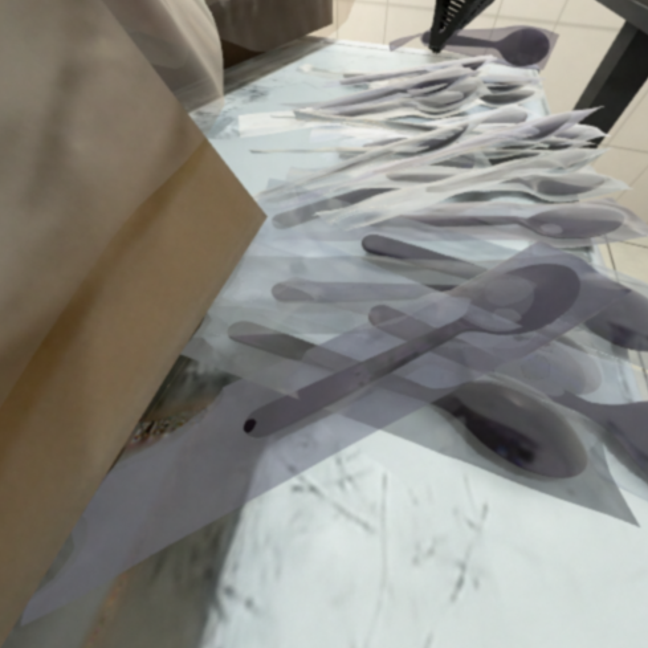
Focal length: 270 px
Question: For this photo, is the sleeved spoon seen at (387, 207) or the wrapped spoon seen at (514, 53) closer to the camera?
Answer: The sleeved spoon is closer to the camera.

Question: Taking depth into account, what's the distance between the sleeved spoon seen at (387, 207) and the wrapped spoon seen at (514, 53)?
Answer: It's about 34.1 cm.

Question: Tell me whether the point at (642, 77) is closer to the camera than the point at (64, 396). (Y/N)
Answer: N.

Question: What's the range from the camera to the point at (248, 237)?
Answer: The camera is 6.2 cm from the point at (248, 237).

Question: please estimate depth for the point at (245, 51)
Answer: I'd say 32.8 cm.

